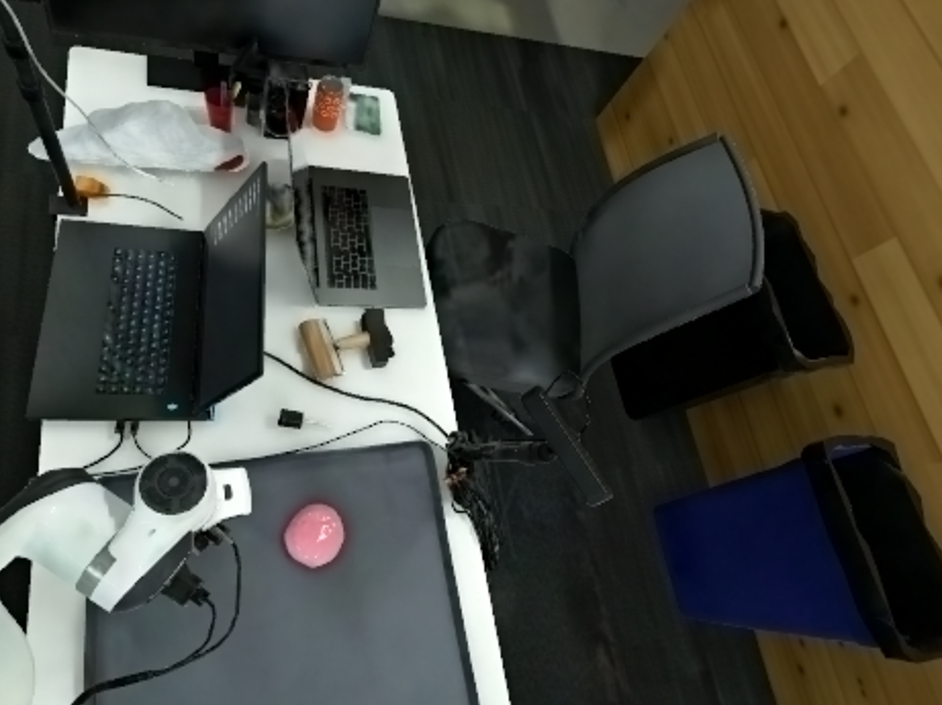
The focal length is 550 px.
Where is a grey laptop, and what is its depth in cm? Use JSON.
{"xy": [372, 256], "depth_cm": 124.5}
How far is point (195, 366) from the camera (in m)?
0.996
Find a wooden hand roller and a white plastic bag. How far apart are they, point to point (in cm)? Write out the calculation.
Wooden hand roller: pixel (381, 338), depth ≈ 114.4 cm
White plastic bag: pixel (186, 144), depth ≈ 111.7 cm
Offset across the image ≈ 55.9 cm
Depth offset = 114.4 − 111.7 = 2.7 cm
Total distance = √(offset across the image² + depth offset²) = √(55.9² + 2.7²) = 56.0 cm
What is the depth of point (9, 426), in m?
1.576
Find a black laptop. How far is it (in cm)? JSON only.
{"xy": [111, 358], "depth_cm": 97.9}
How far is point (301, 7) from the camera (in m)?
1.187
